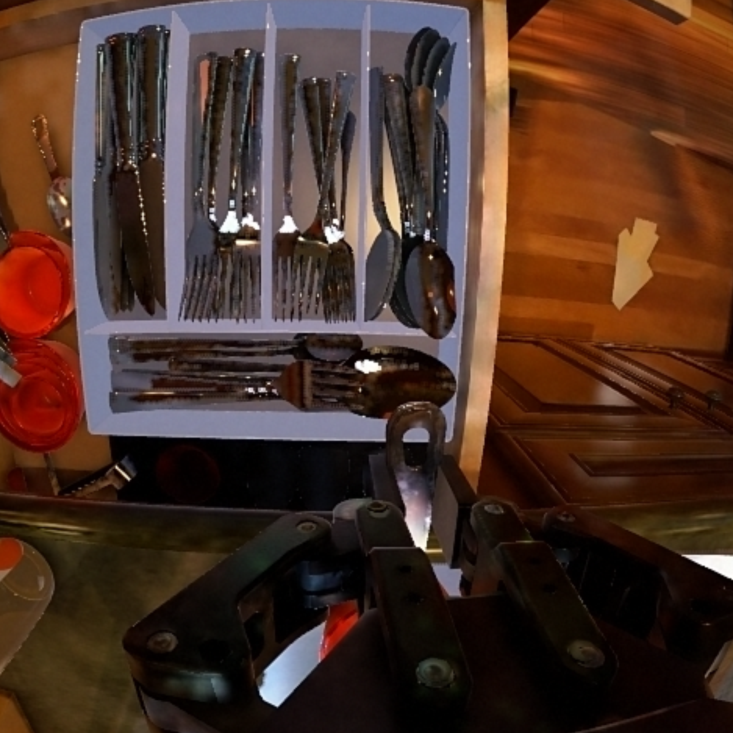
**Question:** How should I move — left/right, up/down — so the gripper aims at the spoon at (439, 241)?
**Answer:** 6.1 centimetres to the right / 8.3 centimetres up

**Question:** From the fingertips, how far forward (along the gripper axis) is the spoon at (439, 241)?
**Answer:** 22.3 centimetres

